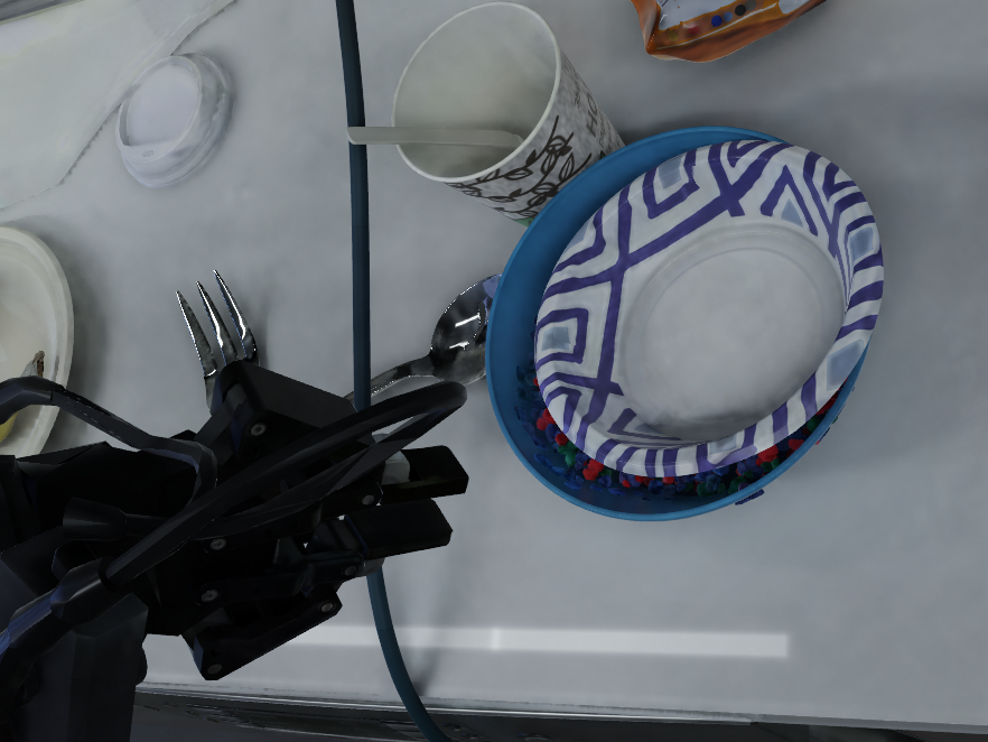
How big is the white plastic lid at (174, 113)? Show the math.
Physical size ≈ 9.3 cm
Edge pixels: (140, 183), (204, 54)
Size in the image = sqrt((204 - 140)^2 + (183 - 54)^2) = 144 px
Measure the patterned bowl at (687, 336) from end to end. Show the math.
Physical size ≈ 15.1 cm
Edge pixels: (574, 444), (845, 173)
Size in the image = sqrt((845 - 574)^2 + (444 - 173)^2) = 383 px
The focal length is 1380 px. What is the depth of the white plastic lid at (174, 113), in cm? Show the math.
Distance = focal length * physical size / size in the image = 1380 * 9.3 / 144 = 89.1 cm
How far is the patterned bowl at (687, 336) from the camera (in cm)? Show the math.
Distance = focal length * physical size / size in the image = 1380 * 15.1 / 383 = 54.4 cm
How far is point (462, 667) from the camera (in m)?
0.67
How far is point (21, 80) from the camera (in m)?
1.00
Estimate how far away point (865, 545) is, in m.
0.58
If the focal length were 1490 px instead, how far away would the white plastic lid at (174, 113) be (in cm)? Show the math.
Distance = focal length * physical size / size in the image = 1490 * 9.3 / 144 = 96.2 cm
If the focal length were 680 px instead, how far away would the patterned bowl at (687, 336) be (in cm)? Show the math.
Distance = focal length * physical size / size in the image = 680 * 15.1 / 383 = 26.8 cm
